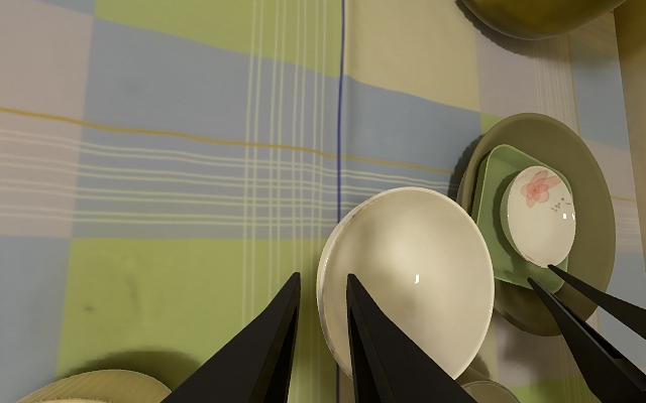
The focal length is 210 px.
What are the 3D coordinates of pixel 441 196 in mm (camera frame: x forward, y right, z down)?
(137, 77, -3)

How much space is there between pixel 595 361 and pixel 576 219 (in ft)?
0.63

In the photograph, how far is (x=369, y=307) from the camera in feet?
0.24

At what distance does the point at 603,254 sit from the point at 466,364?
23.6 cm

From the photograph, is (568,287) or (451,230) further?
(568,287)

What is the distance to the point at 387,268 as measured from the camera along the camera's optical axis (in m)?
0.18

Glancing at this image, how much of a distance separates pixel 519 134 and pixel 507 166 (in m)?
0.03

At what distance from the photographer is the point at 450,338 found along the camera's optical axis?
14.8 centimetres

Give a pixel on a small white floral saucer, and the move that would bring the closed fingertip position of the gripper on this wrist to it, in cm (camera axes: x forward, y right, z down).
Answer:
(525, 210), offset (12.0, 21.6, -3.2)

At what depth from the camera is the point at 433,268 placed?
6.90 inches

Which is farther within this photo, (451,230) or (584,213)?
(584,213)

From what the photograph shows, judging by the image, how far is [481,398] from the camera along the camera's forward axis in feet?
0.63

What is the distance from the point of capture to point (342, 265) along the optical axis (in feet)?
0.55

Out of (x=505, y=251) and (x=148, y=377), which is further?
(x=505, y=251)

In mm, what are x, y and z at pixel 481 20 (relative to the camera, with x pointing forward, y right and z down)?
(244, 182, -208)

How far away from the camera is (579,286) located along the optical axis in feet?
0.50

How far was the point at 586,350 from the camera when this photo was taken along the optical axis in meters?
0.13

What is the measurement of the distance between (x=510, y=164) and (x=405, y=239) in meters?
0.16
